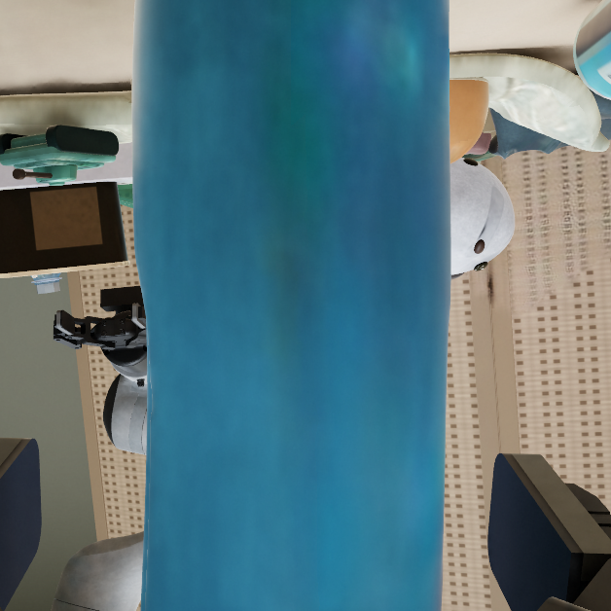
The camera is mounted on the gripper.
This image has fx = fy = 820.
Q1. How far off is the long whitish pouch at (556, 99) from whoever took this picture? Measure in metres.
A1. ~0.441 metres

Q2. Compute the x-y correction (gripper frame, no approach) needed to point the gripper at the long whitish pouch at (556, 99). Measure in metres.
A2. Right 0.152 metres, then up 0.079 metres

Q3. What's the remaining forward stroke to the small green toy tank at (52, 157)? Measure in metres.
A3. ~0.257 metres

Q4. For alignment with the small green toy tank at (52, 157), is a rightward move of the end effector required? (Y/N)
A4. N

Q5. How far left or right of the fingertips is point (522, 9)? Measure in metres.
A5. Right 0.105 metres

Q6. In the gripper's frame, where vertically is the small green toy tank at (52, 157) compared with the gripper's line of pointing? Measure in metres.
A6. Up 0.050 metres

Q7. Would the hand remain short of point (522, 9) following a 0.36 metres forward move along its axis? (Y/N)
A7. N

